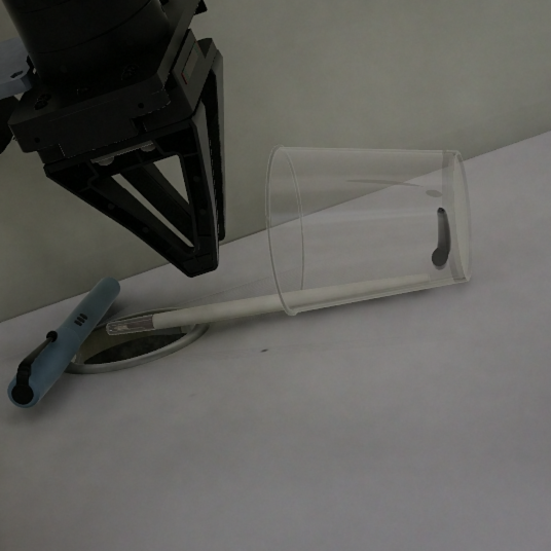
Operator: For my lab report, what is the width of the clear cup, in centimeters? Tell me briefly.
Robot: roughly 6.1 cm
Operator: Work out how far the blue pen at (89, 319) is from the clear cup at (328, 203). Report lengths in centimeters. Tell me briefly.
Robot: That's roughly 13.3 cm.
